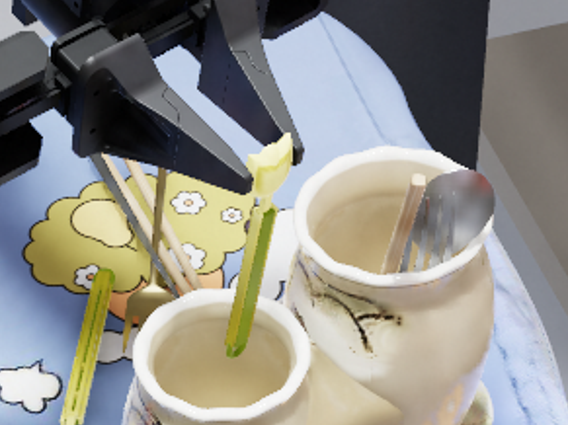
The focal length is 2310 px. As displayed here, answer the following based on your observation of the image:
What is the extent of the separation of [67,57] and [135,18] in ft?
0.127

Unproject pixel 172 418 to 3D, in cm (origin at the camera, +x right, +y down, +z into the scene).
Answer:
(-4.7, 8.7, 98.5)

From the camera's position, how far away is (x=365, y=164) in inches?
40.85

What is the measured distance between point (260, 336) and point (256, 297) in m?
0.045

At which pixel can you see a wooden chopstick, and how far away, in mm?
(387, 268), 978 mm

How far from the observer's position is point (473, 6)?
1533 mm

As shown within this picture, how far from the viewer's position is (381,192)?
3.437 feet

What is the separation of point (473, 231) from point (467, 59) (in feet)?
1.941

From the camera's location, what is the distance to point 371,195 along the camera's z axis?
1.048 meters

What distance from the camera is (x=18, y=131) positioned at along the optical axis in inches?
37.43

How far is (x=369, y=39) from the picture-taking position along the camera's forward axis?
1525 mm

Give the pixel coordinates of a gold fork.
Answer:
(145, 295)

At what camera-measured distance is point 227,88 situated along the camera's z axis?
0.956m

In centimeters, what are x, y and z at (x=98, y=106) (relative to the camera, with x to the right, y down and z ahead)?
(-7.4, -4.3, 92.8)

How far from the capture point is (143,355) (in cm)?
99.7
